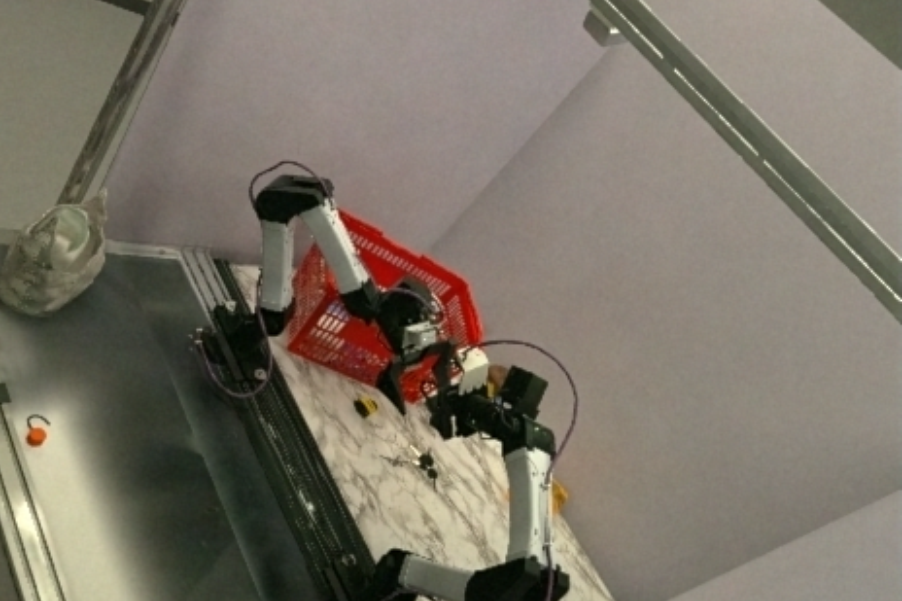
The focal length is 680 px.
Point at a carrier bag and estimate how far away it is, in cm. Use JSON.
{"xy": [45, 253], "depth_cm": 109.8}
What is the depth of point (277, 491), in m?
1.297
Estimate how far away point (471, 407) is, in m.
1.179
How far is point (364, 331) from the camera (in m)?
1.522
